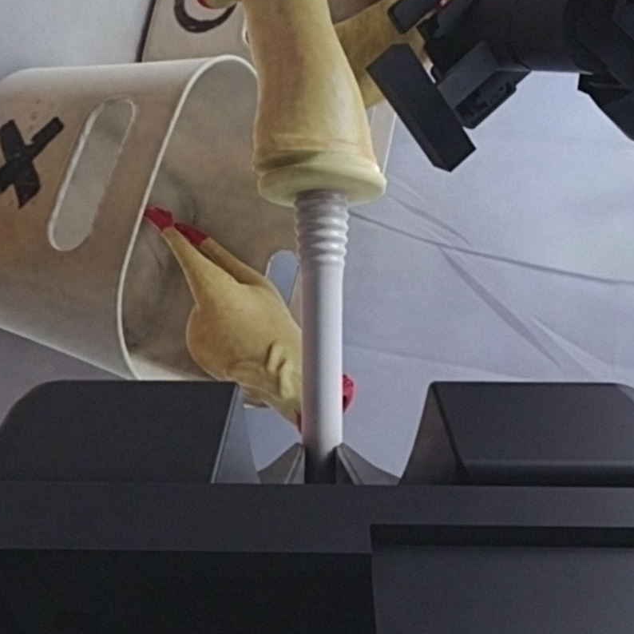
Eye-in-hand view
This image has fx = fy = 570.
farther object (the surface at (300,39) | the surface at (165,352)): the surface at (165,352)
distance camera to the surface at (49,506): 1.6in
the surface at (553,531) → the surface at (263,604) length: 0.9in
spatial distance the surface at (251,261) to the surface at (165,352): 4.1in
range to the surface at (553,531): 1.6in
